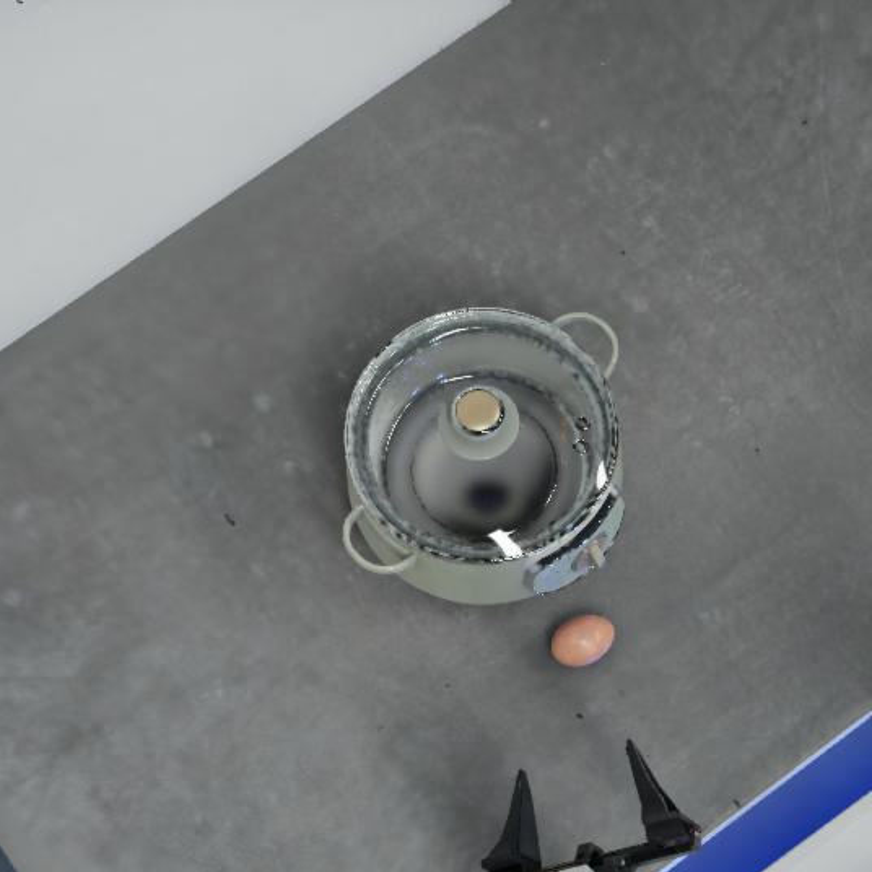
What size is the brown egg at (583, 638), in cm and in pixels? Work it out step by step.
True size ≈ 5.9 cm
Edge pixels: (553, 654), (613, 624)
Size in the image = √((613 - 553)² + (654 - 624)²) = 67 px
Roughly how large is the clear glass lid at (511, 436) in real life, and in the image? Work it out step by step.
True size ≈ 23.5 cm
Edge pixels: (344, 436), (617, 436)
Size in the image = 617 - 344 = 273 px
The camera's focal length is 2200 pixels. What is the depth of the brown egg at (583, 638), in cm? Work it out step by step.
Depth = focal length × true size / size in the image = 2200 × 5.9 / 67 = 193.7 cm
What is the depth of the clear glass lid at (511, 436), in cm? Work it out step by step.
Depth = focal length × true size / size in the image = 2200 × 23.5 / 273 = 189.4 cm
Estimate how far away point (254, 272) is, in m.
2.125
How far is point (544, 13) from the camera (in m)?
2.190
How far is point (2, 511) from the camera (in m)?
2.068
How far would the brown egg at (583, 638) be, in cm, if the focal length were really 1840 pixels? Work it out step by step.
Depth = focal length × true size / size in the image = 1840 × 5.9 / 67 = 162.0 cm
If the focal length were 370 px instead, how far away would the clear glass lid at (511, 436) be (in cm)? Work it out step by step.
Depth = focal length × true size / size in the image = 370 × 23.5 / 273 = 31.8 cm
